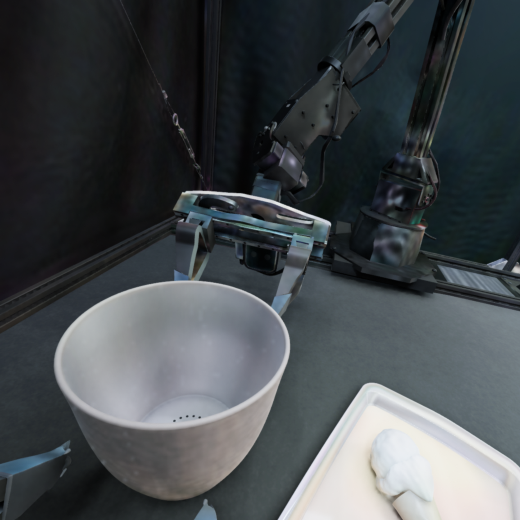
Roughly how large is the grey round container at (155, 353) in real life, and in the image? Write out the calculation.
Physical size ~ 13.5 cm
Edges: (136, 287), (231, 471)
Size in the image = sqrt((231 - 136)**2 + (471 - 287)**2) = 207 px
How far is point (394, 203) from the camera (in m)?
0.518
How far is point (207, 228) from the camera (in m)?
0.267
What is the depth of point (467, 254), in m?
0.750
